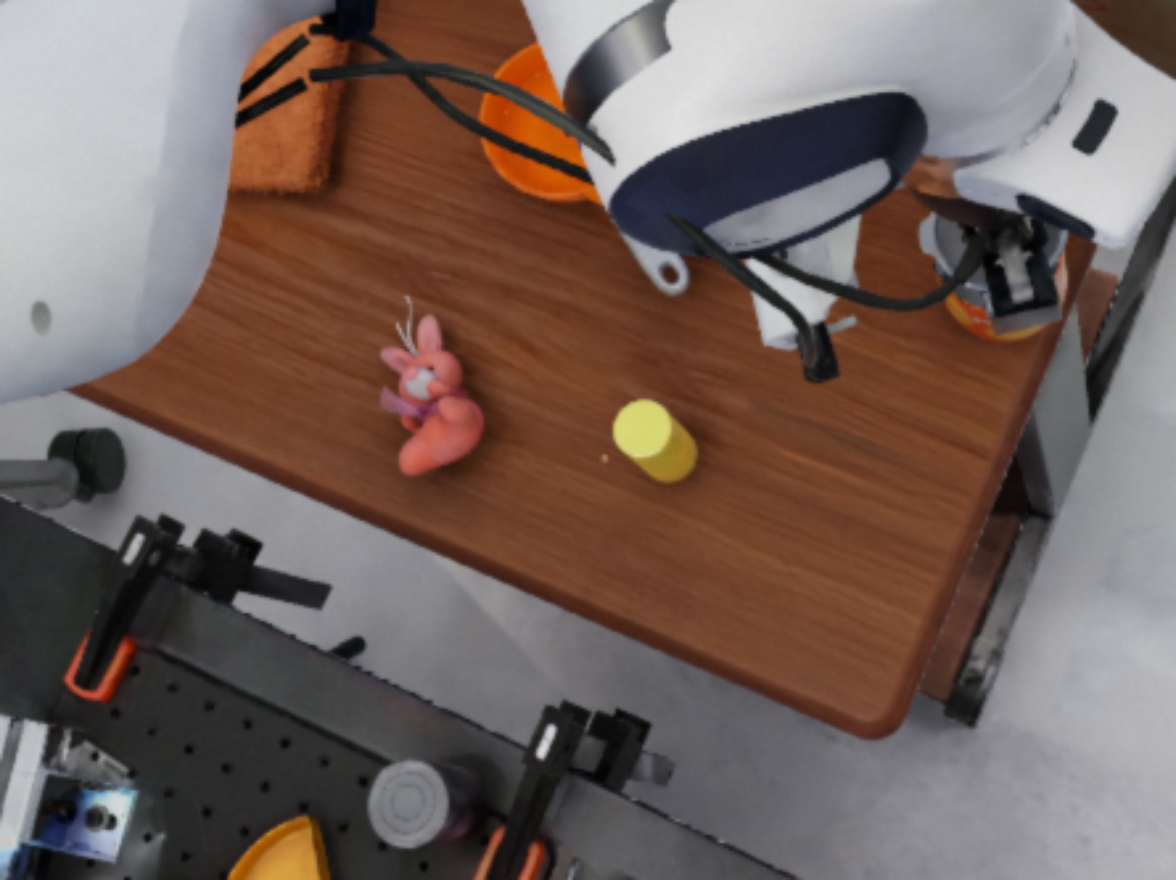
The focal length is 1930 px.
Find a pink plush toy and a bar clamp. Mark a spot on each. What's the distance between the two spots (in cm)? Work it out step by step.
Pink plush toy: at (442, 426), depth ≈ 100.0 cm
Bar clamp: at (558, 749), depth ≈ 97.7 cm
Gap in the image plane ≈ 17.3 cm
Depth gap = 100.0 − 97.7 = 2.3 cm
Straight-line distance = √(gap in the image plane² + depth gap²) = √(17.3² + 2.3²) = 17.5 cm
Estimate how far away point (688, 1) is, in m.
0.63
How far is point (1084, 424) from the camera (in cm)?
158.7
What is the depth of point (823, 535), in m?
0.97
